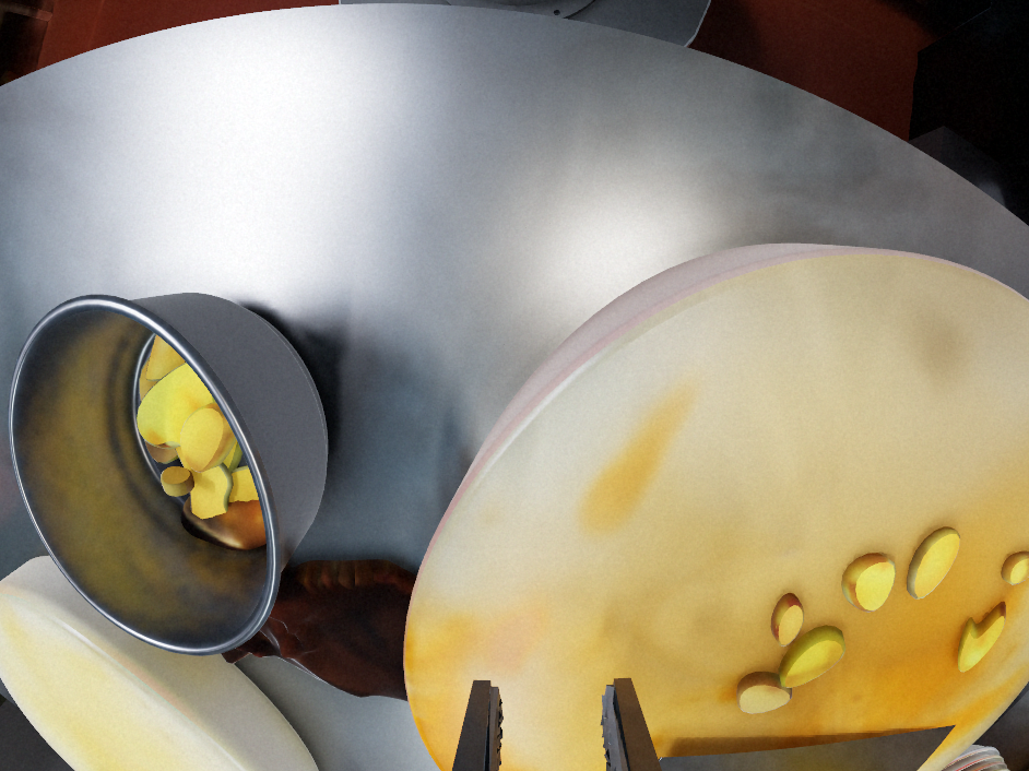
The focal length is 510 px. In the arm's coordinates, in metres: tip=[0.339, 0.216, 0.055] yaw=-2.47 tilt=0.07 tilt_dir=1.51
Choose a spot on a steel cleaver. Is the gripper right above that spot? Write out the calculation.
Steel cleaver: at (851, 769)
Where the gripper would land: (553, 589)
Offset right in the image ≈ 0.169 m
Offset up in the image ≈ -0.132 m
Image right, in the arm's axes = (cos(yaw), sin(yaw)) = (cos(-2.47), sin(-2.47)) = (-0.783, -0.622)
Image up, in the arm's axes = (-sin(yaw), cos(yaw)) = (0.622, -0.783)
Move = offset right * image right + offset up * image up = 0.169 * (-0.783, -0.622) + (-0.132) * (0.622, -0.783) = (-0.214, -0.002) m
Goal = tip + move = (0.339, 0.216) + (-0.214, -0.002) = (0.125, 0.214) m
Distance to move = sqrt((-0.214)^2 + (-0.002)^2) = 0.214 m
Lined up (within 0.02 m)? 0.214 >= 0.02, so no
